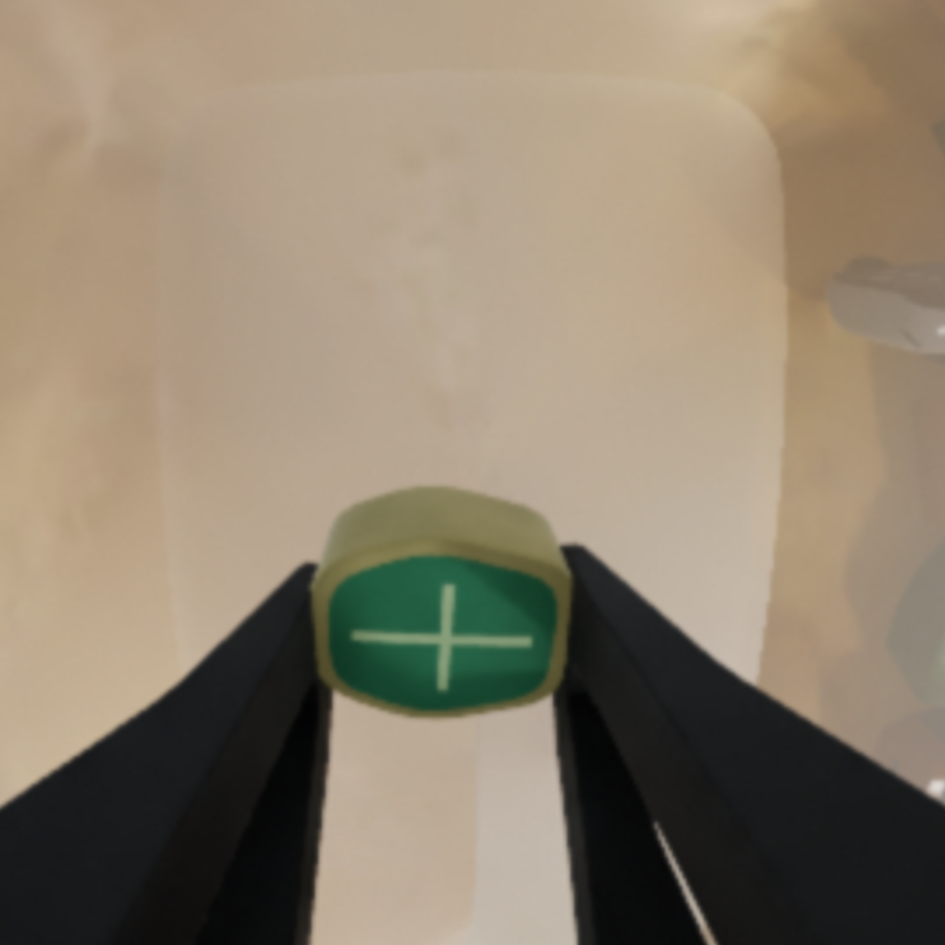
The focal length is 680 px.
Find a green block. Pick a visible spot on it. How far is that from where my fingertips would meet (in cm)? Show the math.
Where the fingertips would meet: pixel (441, 590), depth ≈ 8.6 cm
Green block: pixel (456, 558), depth ≈ 7.1 cm
Forward = object depth - fingertip depth = 7.1 - 8.6 = -1.5 cm
Right of the fingertips ≈ 0.2 cm
Down from the fingertips ≈ -0.6 cm
Straight-line distance = √(forward² + right² + down²) = √((-1.5)² + 0.2² + (-0.6)²) = 1.6 cm
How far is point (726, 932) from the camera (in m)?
0.03
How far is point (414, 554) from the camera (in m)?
0.07
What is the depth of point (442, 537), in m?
0.07
